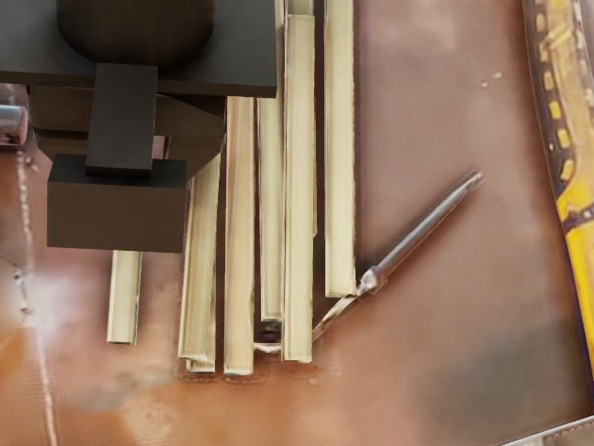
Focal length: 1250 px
Relative to the camera, the light tan bar at pixel x=242, y=140 sits at a depth of 0.547 m.
Of the spot at pixel x=185, y=141 and the spot at pixel x=584, y=85, the more distant from the viewpoint is the spot at pixel x=584, y=85.
The 3D distance between the light tan bar at pixel x=242, y=140 and the steel scriber at pixel x=366, y=284 comes to 0.083 m.
As for the steel scriber at pixel x=366, y=284 and the spot at pixel x=128, y=134, the farther away is the steel scriber at pixel x=366, y=284.
Subtracting the depth of the spot at pixel x=85, y=93 from that of the spot at pixel x=272, y=203 gives 0.103 m.
Straight-line distance, the spot at pixel x=584, y=85 to the spot at pixel x=338, y=44: 0.111 m.
The straight-line distance between the spot at pixel x=185, y=141 and the spot at pixel x=289, y=52 is 0.105 m.
Relative to the camera, the spot at pixel x=289, y=52 sits at a depth of 0.544 m.
